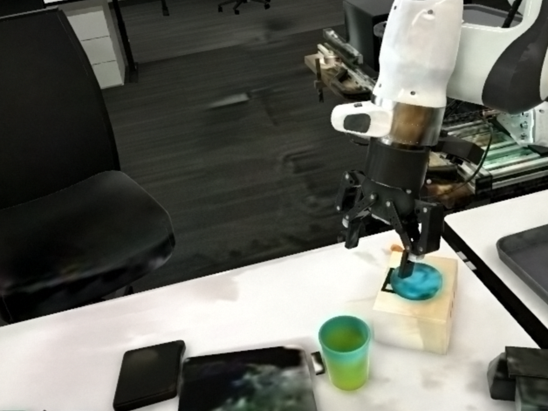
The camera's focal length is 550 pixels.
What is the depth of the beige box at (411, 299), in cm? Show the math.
Physical size: about 11.2 cm
Edge pixels: (377, 294), (454, 307)
Size in pixels = sqrt((454 - 377)^2 + (307 - 294)^2) = 78 px
Depth = focal length * physical size / size in pixels = 550 * 11.2 / 78 = 79.0 cm
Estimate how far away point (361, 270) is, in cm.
92.7
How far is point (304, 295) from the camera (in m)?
0.890
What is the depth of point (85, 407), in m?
0.749
